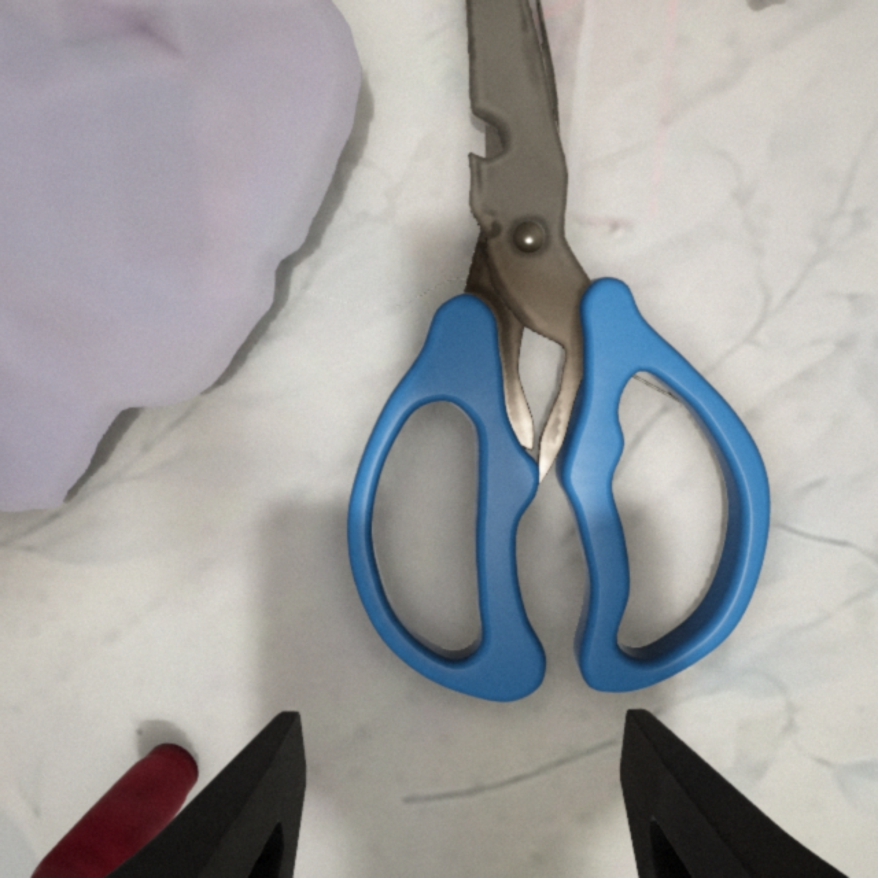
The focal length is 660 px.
What 3D move, in the hand's own frame, puts the fingertips on the blue handled scissors at (x=512, y=240)? A rough figure will do. right: 1 inch / up: 3 inches / forward: 4 inches
Where's the point at (x=549, y=649) relative to the claw, left or right? right
Tell me the sideways distance I'd have to cover to line up with the point at (x=836, y=421). A rough figure will do. right: 4 inches
From where the fingers are now, what move reaches the point at (x=248, y=40)? Give all three directions. A rough figure will do. left: 2 inches / up: 4 inches / forward: 3 inches
Along the gripper frame's vertical axis, how far is the point at (x=836, y=421) from where the gripper points? A rough figure will do. up: 1 inch
